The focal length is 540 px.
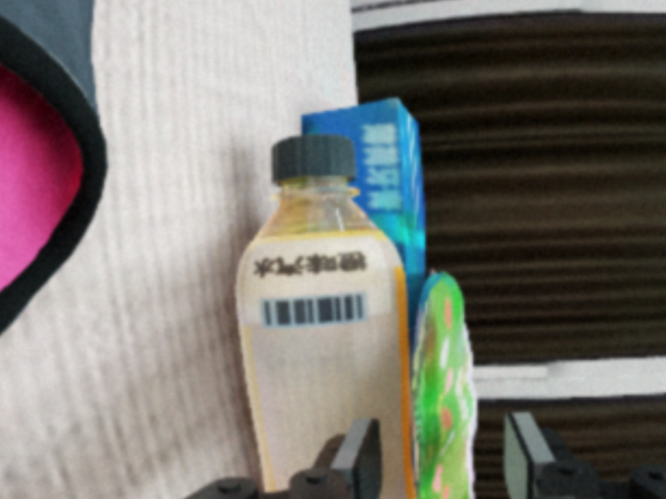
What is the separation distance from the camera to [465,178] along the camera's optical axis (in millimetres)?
608

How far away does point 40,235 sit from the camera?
112mm

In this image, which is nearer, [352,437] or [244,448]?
[352,437]

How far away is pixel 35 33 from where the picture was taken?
87 mm

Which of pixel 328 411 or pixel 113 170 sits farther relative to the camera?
pixel 328 411

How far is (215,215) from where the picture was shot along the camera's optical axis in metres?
0.192

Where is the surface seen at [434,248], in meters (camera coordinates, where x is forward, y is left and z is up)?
(0.652, -0.125, 0.002)

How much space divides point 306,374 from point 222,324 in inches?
1.62

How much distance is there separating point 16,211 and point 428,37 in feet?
1.745

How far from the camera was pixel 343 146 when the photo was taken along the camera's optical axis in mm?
190

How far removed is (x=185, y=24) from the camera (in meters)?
0.175

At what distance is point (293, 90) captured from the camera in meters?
0.261

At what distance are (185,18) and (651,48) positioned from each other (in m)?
0.514

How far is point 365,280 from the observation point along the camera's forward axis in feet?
0.564

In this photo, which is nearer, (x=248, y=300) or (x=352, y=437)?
(x=352, y=437)

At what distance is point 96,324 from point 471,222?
0.543 m

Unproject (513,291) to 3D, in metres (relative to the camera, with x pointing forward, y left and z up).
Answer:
(0.644, -0.225, -0.051)
